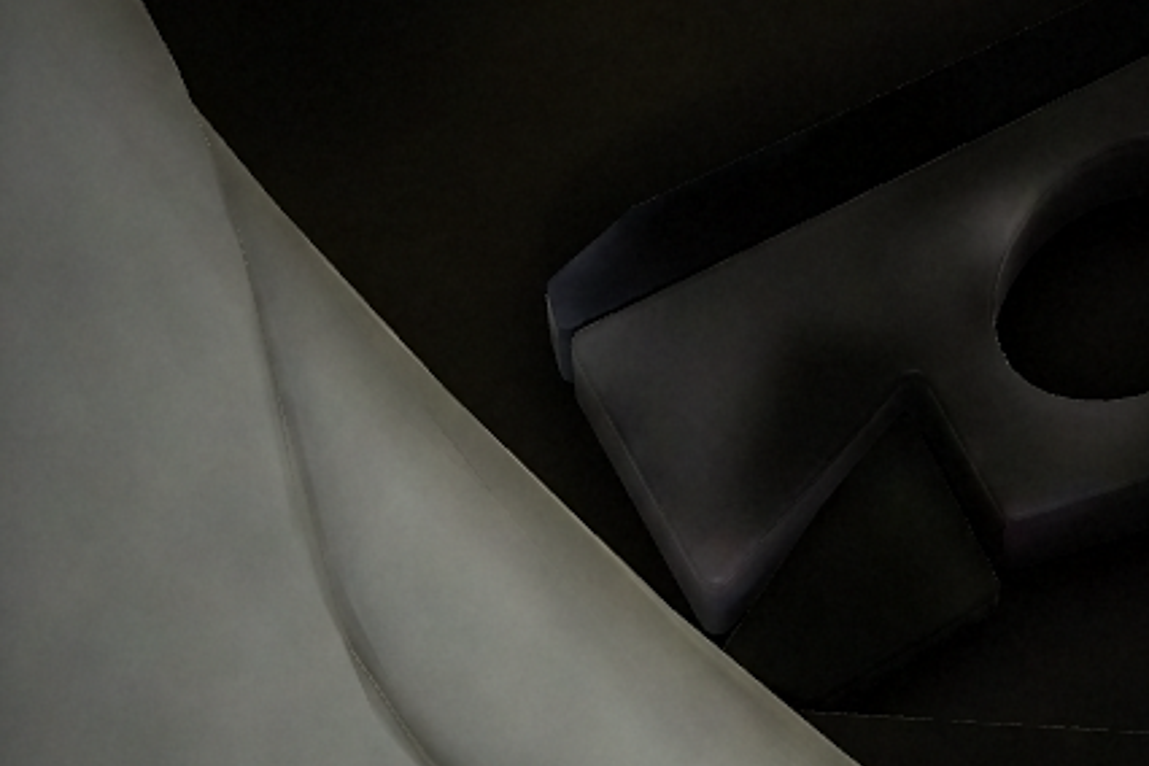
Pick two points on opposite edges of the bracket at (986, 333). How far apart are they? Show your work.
True span ~ 4.4 cm
Edges: (878, 97), (1084, 547)
Span in pixels = sqrt((1084 - 878)**2 + (547 - 97)**2) = 495 px
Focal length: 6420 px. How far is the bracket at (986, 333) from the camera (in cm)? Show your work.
Depth = focal length * true span / span in pixels = 6420 * 4.4 / 495 = 57.1 cm
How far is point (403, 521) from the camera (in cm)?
22.0
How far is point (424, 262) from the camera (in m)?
0.576
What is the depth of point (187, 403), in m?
0.211
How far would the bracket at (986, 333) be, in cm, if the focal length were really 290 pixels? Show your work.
Depth = focal length * true span / span in pixels = 290 * 4.4 / 495 = 2.6 cm
